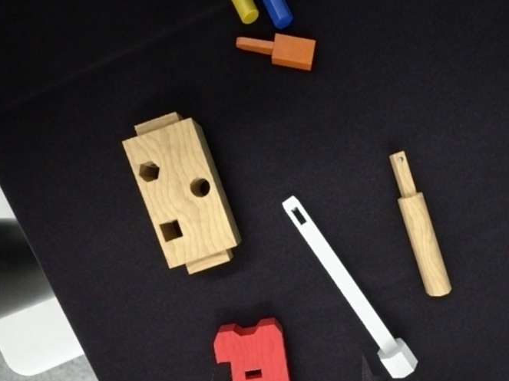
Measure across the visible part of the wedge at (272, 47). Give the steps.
Physical size: about 6.6 cm
Edge pixels: (236, 41), (313, 55)
Apparent size = sqrt((313 - 236)^2 + (55 - 41)^2) = 78 px
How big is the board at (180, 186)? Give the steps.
Physical size: about 12.9 cm
Edge pixels: (156, 118), (209, 267)
Apparent size = sqrt((209 - 156)^2 + (267 - 118)^2) = 158 px
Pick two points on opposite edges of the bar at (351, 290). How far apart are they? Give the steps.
Physical size: about 18.2 cm
Edge pixels: (288, 199), (408, 373)
Apparent size = sqrt((408 - 288)^2 + (373 - 199)^2) = 211 px
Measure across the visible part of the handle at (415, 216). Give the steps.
Physical size: about 12.9 cm
Edge pixels: (396, 153), (440, 295)
Apparent size = sqrt((440 - 396)^2 + (295 - 153)^2) = 149 px
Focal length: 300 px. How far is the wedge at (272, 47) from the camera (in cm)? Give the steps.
Depth = focal length * physical size / apparent size = 300 * 6.6 / 78 = 25.4 cm
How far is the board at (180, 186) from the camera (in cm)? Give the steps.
Depth = focal length * physical size / apparent size = 300 * 12.9 / 158 = 24.5 cm
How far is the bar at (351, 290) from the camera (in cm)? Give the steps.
Depth = focal length * physical size / apparent size = 300 * 18.2 / 211 = 25.9 cm
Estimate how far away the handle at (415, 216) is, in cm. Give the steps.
Depth = focal length * physical size / apparent size = 300 * 12.9 / 149 = 26.0 cm
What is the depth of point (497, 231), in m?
0.280
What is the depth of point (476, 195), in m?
0.277
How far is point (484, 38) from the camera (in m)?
0.269
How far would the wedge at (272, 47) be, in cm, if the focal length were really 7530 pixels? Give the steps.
Depth = focal length * physical size / apparent size = 7530 * 6.6 / 78 = 637.2 cm
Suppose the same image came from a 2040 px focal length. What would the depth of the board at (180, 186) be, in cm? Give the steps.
Depth = focal length * physical size / apparent size = 2040 * 12.9 / 158 = 166.6 cm
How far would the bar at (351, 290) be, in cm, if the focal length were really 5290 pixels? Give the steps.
Depth = focal length * physical size / apparent size = 5290 * 18.2 / 211 = 456.3 cm
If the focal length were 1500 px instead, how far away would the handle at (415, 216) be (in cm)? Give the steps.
Depth = focal length * physical size / apparent size = 1500 * 12.9 / 149 = 129.9 cm
